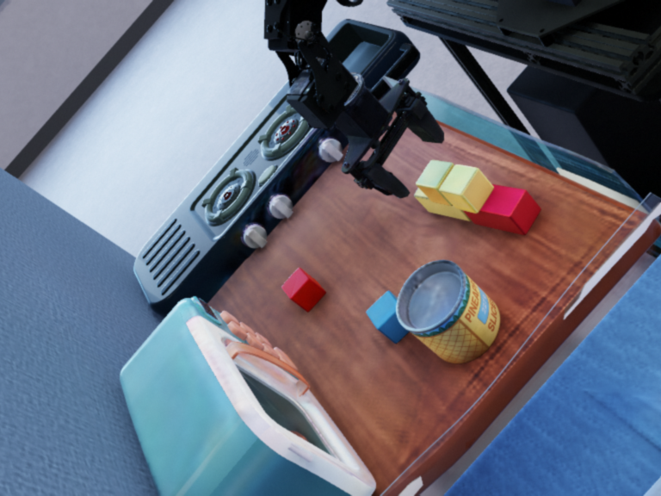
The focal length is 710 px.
How far are point <440, 300> and the long red block at <500, 205> from each other? Give it in metres. Roughly 0.107 m.
Need the camera-distance difference: point <547, 132> minus the yellow cube at <470, 185>. Give it in metres. Roughly 0.514 m.
What distance separates point <596, 18> from the camera? Give it in metres. Roughly 0.759 m.
Which one's nearer, point <245, 399> or point <440, 300>? Point <245, 399>.
Depth of the long red block at <500, 205> from the viewer? Give it in metres. Roughly 0.606 m.
Which of point <455, 14> and point <166, 381> is at the greater distance from the camera? Point <455, 14>.
